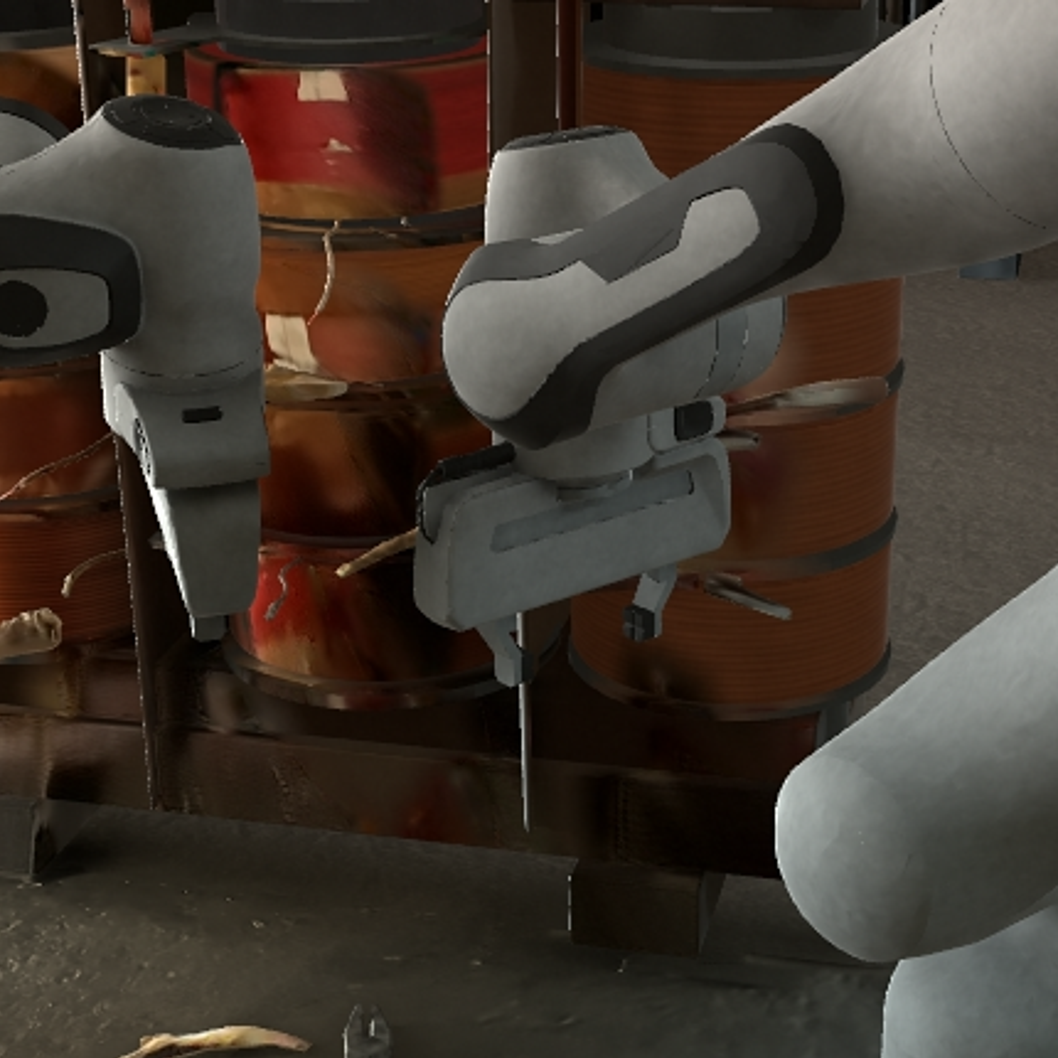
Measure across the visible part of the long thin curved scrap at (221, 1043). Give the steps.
Real span: about 10.6 cm
Edge pixels: (125, 1056), (293, 1035)
Span in the image = sqrt((293 - 125)^2 + (1056 - 1035)^2) = 169 px
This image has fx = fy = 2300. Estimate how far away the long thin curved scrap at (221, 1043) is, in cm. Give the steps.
Distance from the camera = focal length * real span / span in the image = 2300 * 10.6 / 169 = 144.3 cm
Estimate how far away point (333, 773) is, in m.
1.594
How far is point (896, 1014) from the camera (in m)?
1.083
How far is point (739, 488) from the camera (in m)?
1.448
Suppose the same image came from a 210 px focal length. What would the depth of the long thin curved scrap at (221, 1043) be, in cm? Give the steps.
Distance from the camera = focal length * real span / span in the image = 210 * 10.6 / 169 = 13.2 cm
